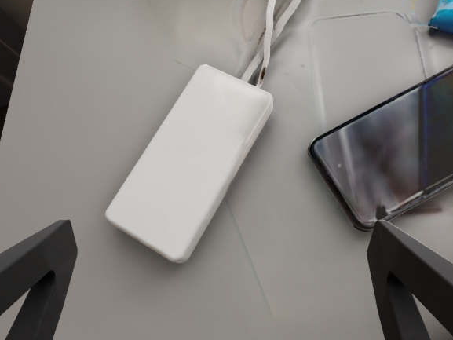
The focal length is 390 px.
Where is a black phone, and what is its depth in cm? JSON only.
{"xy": [378, 177], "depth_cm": 28.0}
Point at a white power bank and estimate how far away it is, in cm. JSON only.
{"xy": [214, 137], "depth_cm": 29.0}
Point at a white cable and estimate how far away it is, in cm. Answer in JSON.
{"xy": [282, 22], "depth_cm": 33.3}
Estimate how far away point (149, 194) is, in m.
0.282
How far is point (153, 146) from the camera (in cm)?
29.3
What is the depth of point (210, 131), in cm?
29.2
